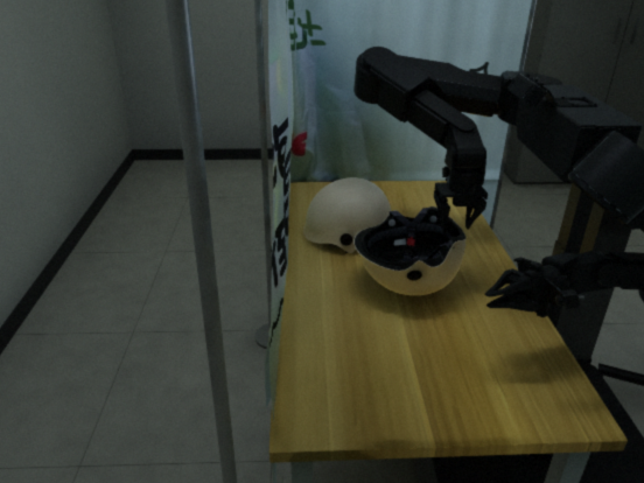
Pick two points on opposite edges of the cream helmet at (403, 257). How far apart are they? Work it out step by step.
Actual span ≈ 24.2 cm
Edges: (373, 277), (457, 223)
Apparent span = √((457 − 373)² + (277 − 223)²) = 100 px
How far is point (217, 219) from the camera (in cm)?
297.1
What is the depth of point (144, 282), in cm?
244.2
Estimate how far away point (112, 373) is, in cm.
194.5
